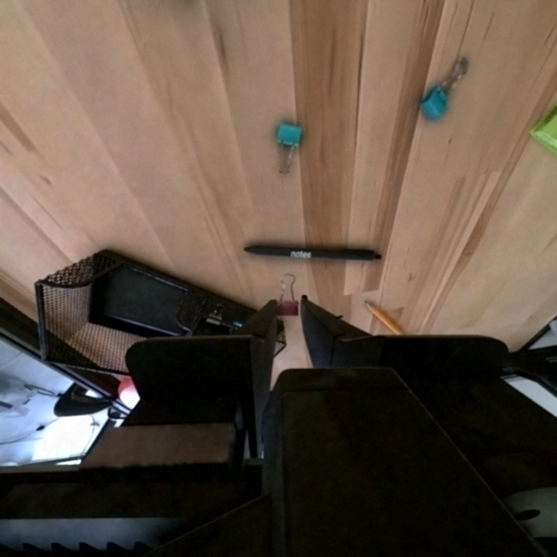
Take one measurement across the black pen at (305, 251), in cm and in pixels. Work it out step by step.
Physical size ≈ 14.1 cm
Edges: (243, 248), (381, 256)
Size in pixels = √((381 - 243)² + (256 - 248)²) = 138 px
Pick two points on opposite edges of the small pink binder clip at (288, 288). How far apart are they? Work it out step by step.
Physical size ≈ 2.8 cm
Edges: (288, 273), (288, 316)
Size in pixels = 316 - 273 = 43 px
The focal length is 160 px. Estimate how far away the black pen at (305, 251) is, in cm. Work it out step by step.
Distance = focal length · physical size / size in pixels = 160 · 14.1 / 138 = 16.3 cm
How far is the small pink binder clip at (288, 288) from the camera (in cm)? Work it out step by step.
Distance = focal length · physical size / size in pixels = 160 · 2.8 / 43 = 10.4 cm
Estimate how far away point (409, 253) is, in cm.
18.0
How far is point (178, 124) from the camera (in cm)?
11.0
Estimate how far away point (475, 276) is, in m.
0.205
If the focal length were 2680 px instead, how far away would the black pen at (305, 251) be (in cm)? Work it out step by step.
Distance = focal length · physical size / size in pixels = 2680 · 14.1 / 138 = 273.8 cm
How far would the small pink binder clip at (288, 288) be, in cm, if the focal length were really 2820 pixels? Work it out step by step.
Distance = focal length · physical size / size in pixels = 2820 · 2.8 / 43 = 183.6 cm
